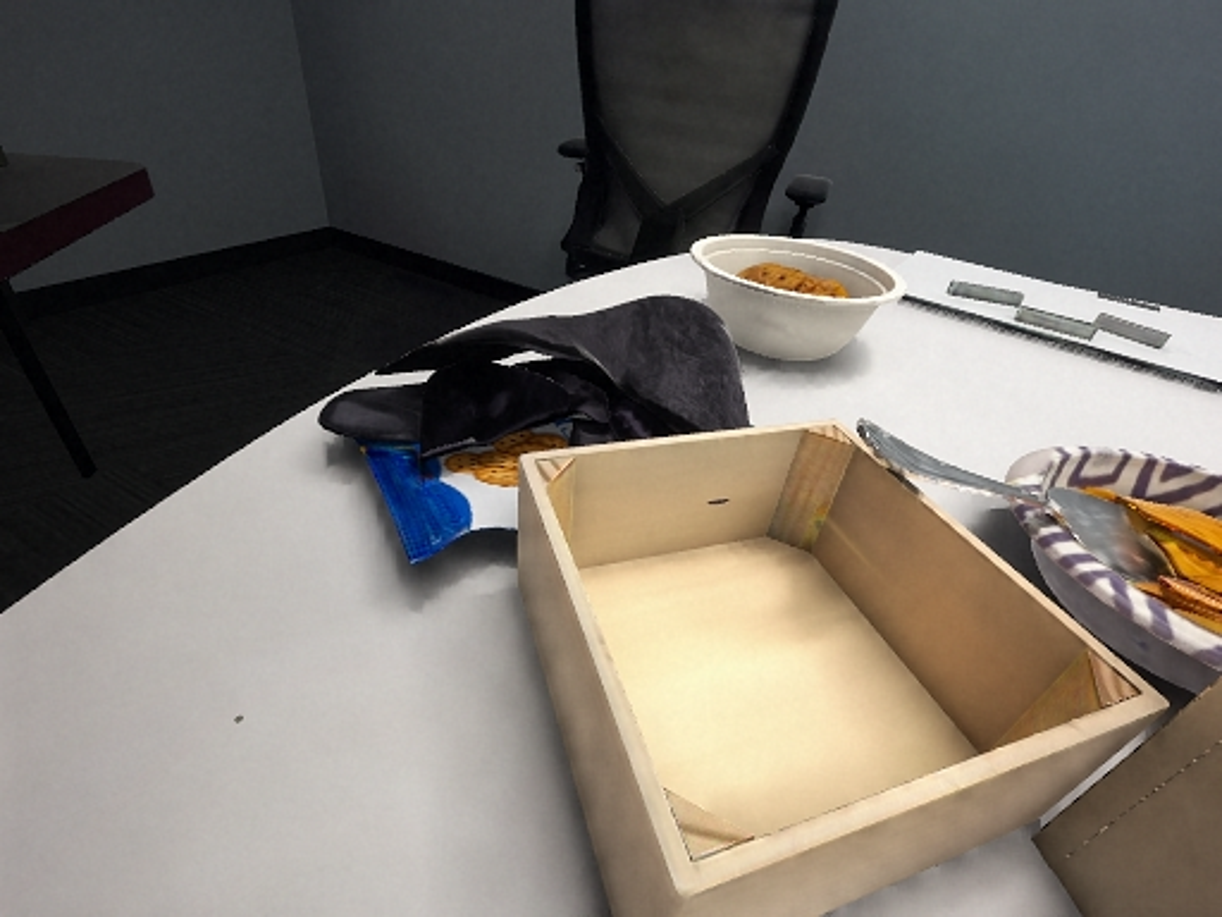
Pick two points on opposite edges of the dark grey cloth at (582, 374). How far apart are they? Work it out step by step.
Real size ≈ 19.5 cm
Opposite edges: (325, 403), (737, 357)
Apparent size = √((737 - 325)² + (403 - 357)²) = 415 px
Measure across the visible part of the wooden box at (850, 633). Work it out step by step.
Real size ≈ 14.2 cm
Opposite edges: (556, 717), (1031, 583)
Apparent size = √((1031 - 556)² + (717 - 583)²) = 494 px
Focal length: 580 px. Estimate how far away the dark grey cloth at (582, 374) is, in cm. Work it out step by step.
Distance = focal length · real size / apparent size = 580 · 19.5 / 415 = 27.3 cm
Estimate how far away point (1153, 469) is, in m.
0.280
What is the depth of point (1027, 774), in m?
0.128
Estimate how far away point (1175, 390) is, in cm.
45.3
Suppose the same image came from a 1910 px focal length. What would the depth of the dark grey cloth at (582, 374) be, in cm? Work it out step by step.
Distance = focal length · real size / apparent size = 1910 · 19.5 / 415 = 89.7 cm
